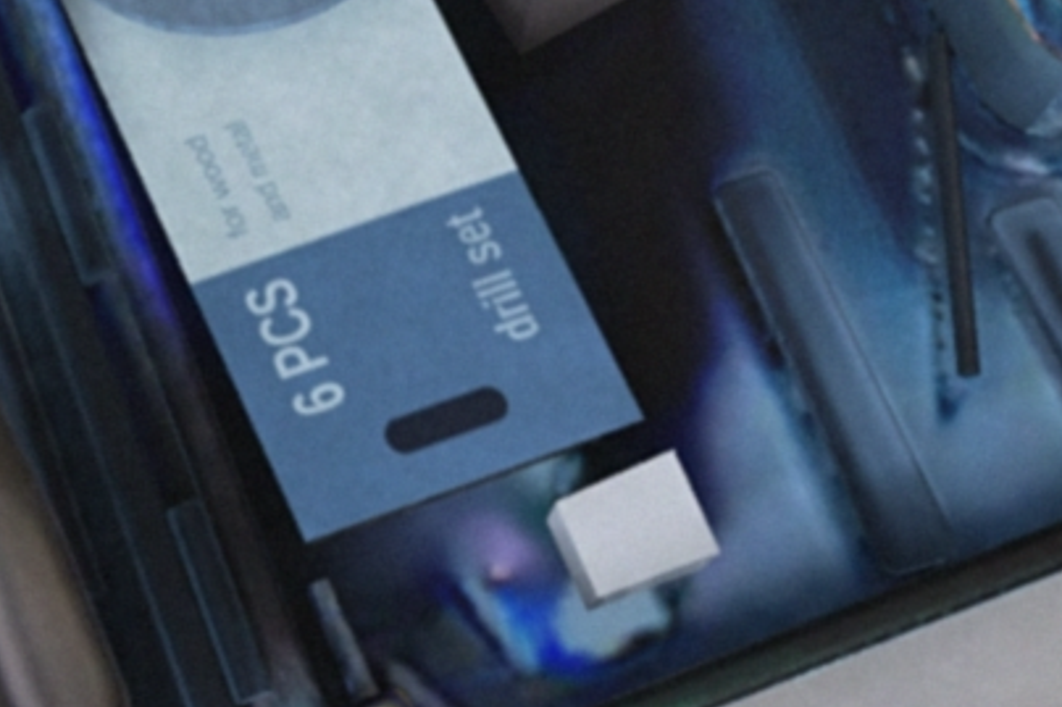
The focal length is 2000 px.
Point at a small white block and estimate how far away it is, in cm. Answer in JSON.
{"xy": [608, 542], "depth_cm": 36.9}
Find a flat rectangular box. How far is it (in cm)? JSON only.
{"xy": [350, 300], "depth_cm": 37.1}
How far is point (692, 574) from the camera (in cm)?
38.6
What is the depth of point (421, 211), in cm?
37.7
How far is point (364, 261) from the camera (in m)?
0.374
